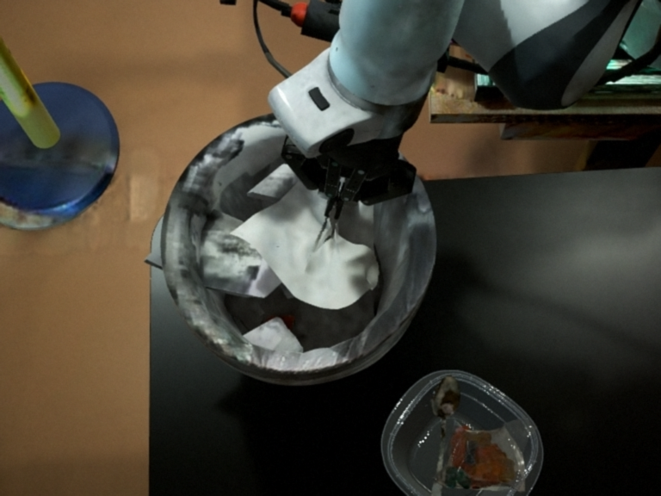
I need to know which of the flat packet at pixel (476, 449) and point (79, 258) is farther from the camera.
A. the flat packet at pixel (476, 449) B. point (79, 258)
B

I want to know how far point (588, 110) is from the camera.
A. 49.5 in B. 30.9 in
A

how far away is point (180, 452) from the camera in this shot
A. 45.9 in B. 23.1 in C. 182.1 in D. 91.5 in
A

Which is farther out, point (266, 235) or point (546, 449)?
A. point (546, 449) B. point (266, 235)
A

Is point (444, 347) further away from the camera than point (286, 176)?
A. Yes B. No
A

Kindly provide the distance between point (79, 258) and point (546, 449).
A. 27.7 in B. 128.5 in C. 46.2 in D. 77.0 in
C

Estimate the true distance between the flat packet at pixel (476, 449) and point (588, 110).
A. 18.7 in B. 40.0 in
A

